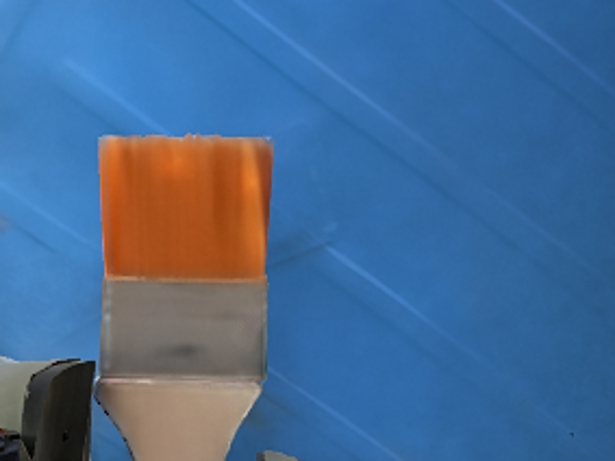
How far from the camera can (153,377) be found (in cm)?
9.9

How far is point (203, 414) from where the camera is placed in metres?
0.103

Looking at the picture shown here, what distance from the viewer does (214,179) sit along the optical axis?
0.099 meters

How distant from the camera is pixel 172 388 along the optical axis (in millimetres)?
101

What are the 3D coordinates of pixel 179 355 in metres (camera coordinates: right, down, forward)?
(-0.025, 0.024, 0.100)

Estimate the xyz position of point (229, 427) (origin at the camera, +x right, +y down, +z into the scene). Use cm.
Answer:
(-1.7, 3.9, 10.5)

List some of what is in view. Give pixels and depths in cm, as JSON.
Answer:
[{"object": "wooden paint brush", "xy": [187, 344], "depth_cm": 10.0}]

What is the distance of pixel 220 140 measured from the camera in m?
0.099

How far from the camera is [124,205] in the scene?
9.5 centimetres

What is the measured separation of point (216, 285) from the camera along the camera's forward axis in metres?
0.100

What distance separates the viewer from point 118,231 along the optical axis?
0.314 feet
